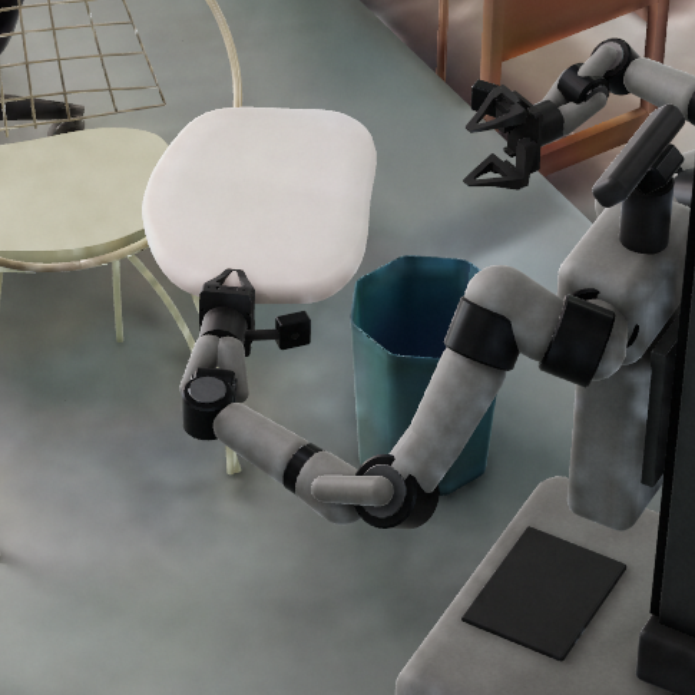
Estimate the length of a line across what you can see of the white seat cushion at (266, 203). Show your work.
Real size ≈ 30.0 cm
Edges: (146, 189), (369, 216)
Apparent size = sqrt((369 - 146)^2 + (216 - 189)^2) = 225 px
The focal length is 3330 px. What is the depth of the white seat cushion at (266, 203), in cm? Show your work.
Depth = focal length * real size / apparent size = 3330 * 30.0 / 225 = 444.0 cm
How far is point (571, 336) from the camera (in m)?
3.86
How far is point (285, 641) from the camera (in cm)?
463.4
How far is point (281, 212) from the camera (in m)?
4.38
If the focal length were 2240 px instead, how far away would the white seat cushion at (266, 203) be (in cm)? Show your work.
Depth = focal length * real size / apparent size = 2240 * 30.0 / 225 = 298.7 cm
